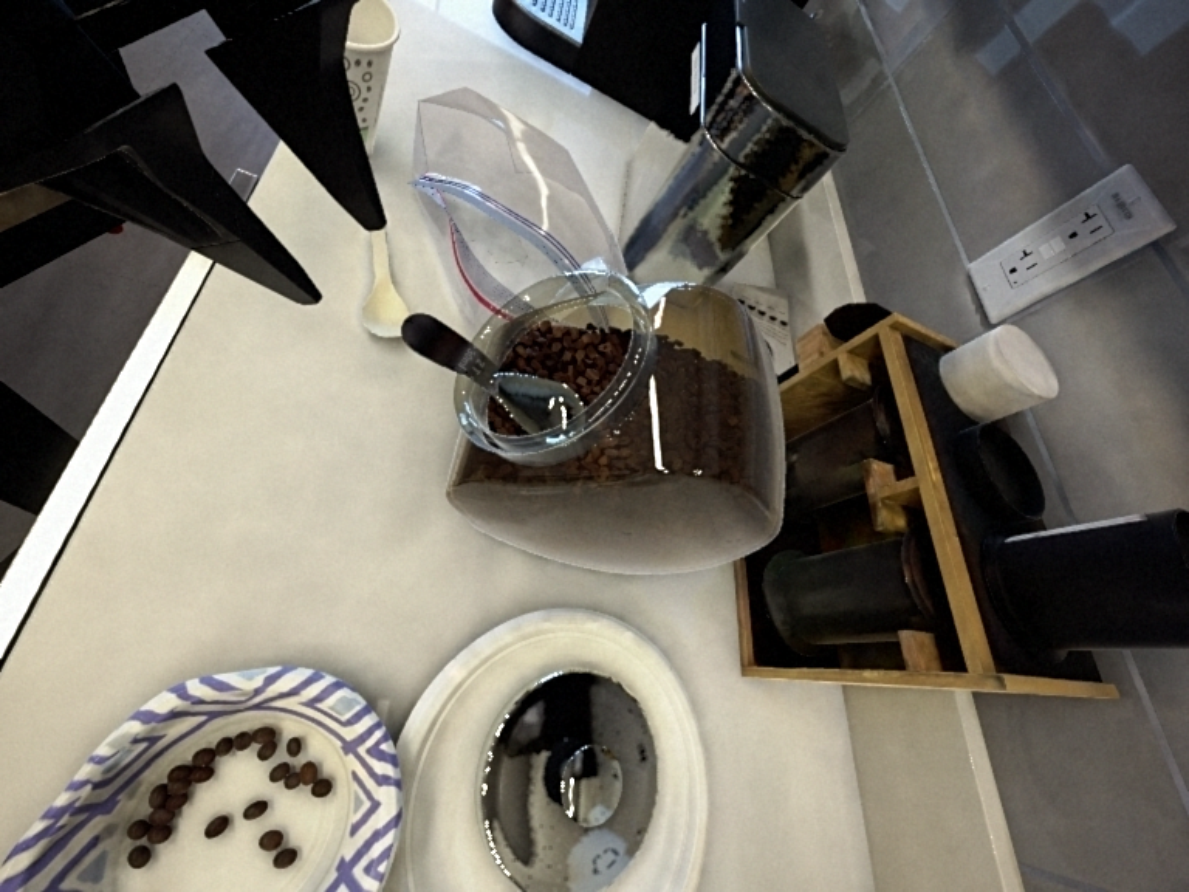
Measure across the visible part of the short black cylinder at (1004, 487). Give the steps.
Physical size ≈ 7.0 cm
Endpoints: (974, 426), (1022, 523)
Size in pixels = √((1022 - 974)² + (523 - 426)²) = 108 px
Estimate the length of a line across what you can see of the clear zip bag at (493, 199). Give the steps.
Physical size ≈ 14.7 cm
Endpoints: (428, 226), (577, 166)
Size in pixels = √((577 - 428)² + (226 - 166)²) = 161 px
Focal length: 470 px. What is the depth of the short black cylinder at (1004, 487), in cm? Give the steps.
Distance from the camera = focal length · physical size / size in pixels = 470 · 7.0 / 108 = 30.5 cm
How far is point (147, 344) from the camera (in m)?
0.354
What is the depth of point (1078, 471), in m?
0.347
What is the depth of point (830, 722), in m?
0.432
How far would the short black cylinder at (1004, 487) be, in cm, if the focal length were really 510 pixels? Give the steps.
Distance from the camera = focal length · physical size / size in pixels = 510 · 7.0 / 108 = 33.1 cm
